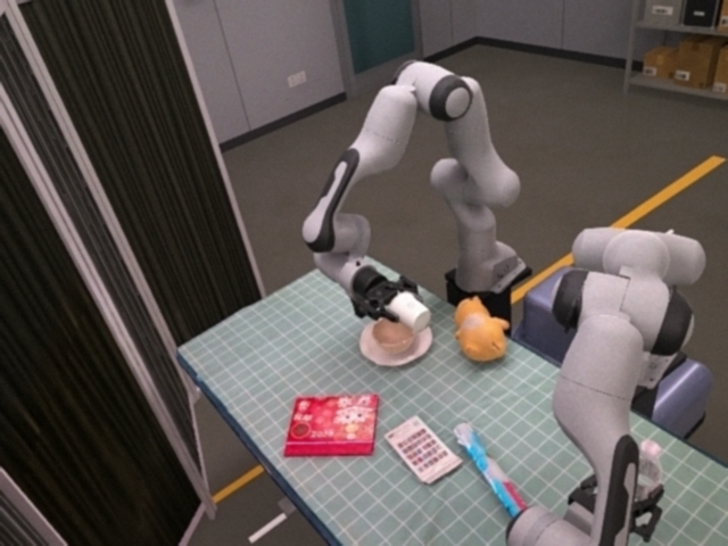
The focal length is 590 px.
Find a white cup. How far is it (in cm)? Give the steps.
Location: (415, 314)
Edge pixels: (395, 296), (426, 328)
Span in pixels = √((426 − 395)² + (328 − 296)²) = 45 px
Real span ≈ 9.8 cm
Distance from the camera = focal length × real span / span in pixels = 590 × 9.8 / 45 = 128.5 cm
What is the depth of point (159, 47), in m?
2.047
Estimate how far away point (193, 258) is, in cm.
242.1
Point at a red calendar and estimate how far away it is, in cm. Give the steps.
Location: (358, 413)
Edge pixels: (290, 426), (376, 424)
Span in pixels = √((376 − 290)² + (426 − 424)²) = 86 px
Real span ≈ 21.6 cm
Distance from the camera = focal length × real span / span in pixels = 590 × 21.6 / 86 = 148.2 cm
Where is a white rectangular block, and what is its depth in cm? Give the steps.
Location: (428, 458)
Edge pixels: (406, 463), (437, 436)
Span in pixels = √((437 − 406)² + (463 − 436)²) = 41 px
Real span ≈ 9.8 cm
Distance from the camera = focal length × real span / span in pixels = 590 × 9.8 / 41 = 141.0 cm
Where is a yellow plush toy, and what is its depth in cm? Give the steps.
Location: (487, 337)
Edge pixels: (458, 328), (508, 328)
Span in pixels = 508 − 458 = 50 px
Real span ≈ 13.0 cm
Distance from the camera = focal length × real span / span in pixels = 590 × 13.0 / 50 = 153.4 cm
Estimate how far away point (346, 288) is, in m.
1.423
